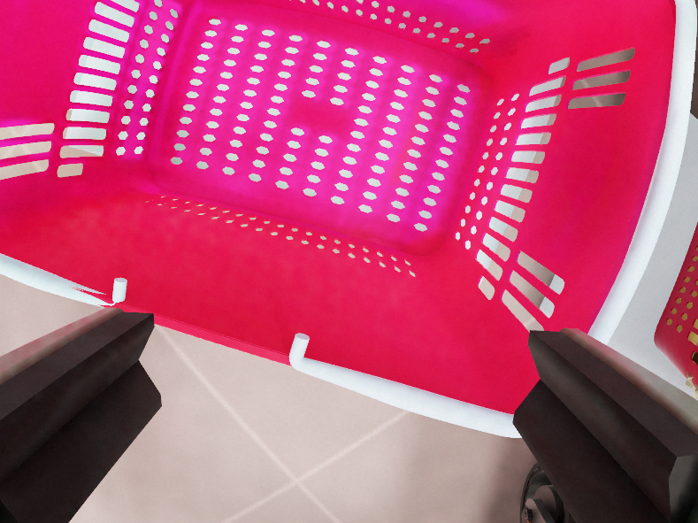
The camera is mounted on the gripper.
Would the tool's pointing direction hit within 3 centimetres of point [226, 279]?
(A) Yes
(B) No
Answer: B
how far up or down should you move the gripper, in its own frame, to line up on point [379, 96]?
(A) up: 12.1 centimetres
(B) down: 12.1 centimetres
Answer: A
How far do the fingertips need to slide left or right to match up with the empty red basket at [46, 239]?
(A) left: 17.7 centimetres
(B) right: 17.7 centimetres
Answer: A
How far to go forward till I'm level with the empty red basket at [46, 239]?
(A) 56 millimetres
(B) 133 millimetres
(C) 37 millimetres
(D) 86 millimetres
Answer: B
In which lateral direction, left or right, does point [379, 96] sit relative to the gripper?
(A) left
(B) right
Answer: B
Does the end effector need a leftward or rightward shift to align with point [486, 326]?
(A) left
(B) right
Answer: B
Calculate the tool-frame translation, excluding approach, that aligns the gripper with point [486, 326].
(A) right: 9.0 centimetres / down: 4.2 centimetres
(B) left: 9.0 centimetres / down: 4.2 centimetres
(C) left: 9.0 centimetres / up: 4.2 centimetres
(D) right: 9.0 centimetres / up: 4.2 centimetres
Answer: A
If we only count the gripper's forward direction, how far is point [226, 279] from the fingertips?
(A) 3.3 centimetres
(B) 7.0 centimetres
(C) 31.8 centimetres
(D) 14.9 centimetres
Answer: D
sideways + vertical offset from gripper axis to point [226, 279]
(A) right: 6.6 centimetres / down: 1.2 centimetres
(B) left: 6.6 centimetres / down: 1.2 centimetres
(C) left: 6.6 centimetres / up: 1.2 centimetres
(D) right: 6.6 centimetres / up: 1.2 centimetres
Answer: B
